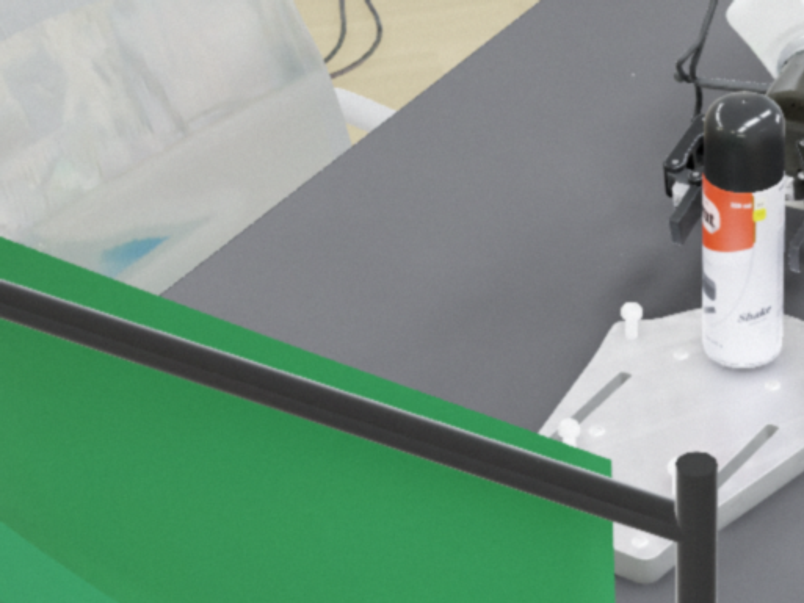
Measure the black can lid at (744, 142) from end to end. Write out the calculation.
Actual size ≈ 6.4 cm
Endpoints: (744, 90), (744, 192)
Size in the image = 192 - 90 = 102 px
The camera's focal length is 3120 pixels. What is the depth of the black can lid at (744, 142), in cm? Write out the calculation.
Distance = focal length × actual size / size in the image = 3120 × 6.4 / 102 = 195.8 cm
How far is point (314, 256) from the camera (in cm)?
221.8
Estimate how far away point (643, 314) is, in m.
2.151
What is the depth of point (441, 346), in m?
2.124
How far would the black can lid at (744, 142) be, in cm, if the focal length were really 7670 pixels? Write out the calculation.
Distance = focal length × actual size / size in the image = 7670 × 6.4 / 102 = 481.3 cm
